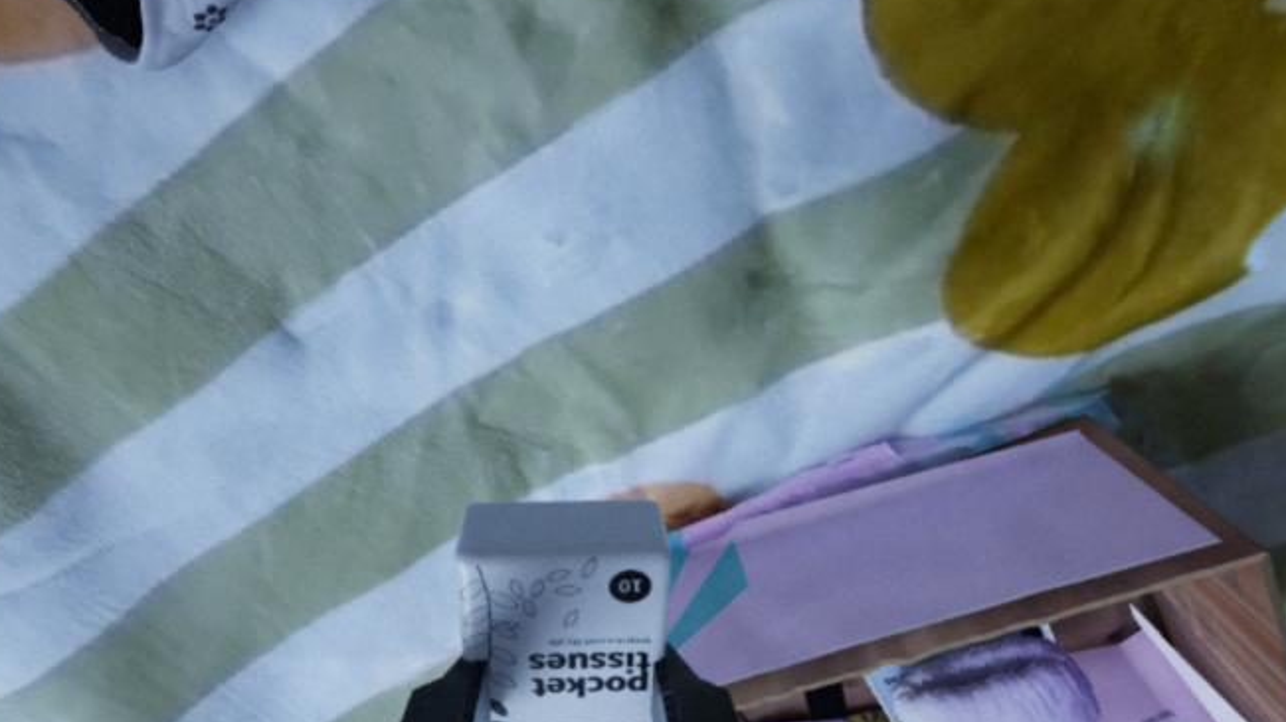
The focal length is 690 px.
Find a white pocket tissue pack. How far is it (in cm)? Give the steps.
Pixel: (566, 641)
Opposite edges: (461, 630), (666, 630)
Apparent span = 666 - 461 = 205 px
Physical span ~ 4.5 cm
Depth = focal length * physical span / apparent span = 690 * 4.5 / 205 = 15.1 cm
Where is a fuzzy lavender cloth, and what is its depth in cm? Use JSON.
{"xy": [942, 705], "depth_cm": 31.3}
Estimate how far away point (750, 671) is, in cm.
27.4
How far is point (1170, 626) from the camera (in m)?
0.34
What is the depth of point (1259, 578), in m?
0.22
